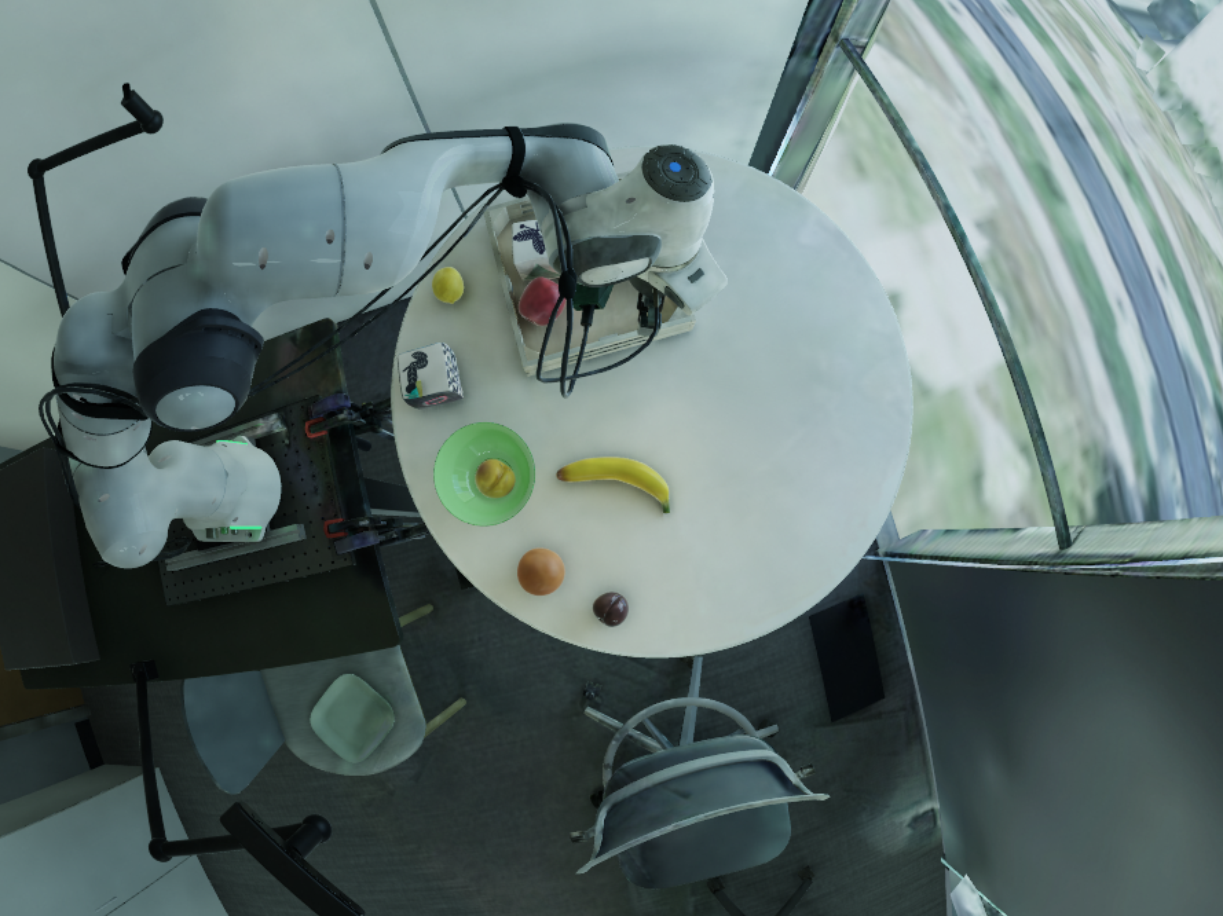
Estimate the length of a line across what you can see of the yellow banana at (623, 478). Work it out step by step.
Physical size ≈ 15.3 cm
Edges: (572, 462), (668, 492)
Apparent size = sqrt((668 - 572)^2 + (492 - 462)^2) = 101 px
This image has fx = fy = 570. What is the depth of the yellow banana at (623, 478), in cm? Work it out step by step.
Distance = focal length * physical size / apparent size = 570 * 15.3 / 101 = 86.3 cm
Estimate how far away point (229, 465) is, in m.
0.733
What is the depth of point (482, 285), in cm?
95.8
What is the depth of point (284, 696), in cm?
136.7
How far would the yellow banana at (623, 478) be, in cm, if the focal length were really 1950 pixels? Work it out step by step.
Distance = focal length * physical size / apparent size = 1950 * 15.3 / 101 = 295.4 cm
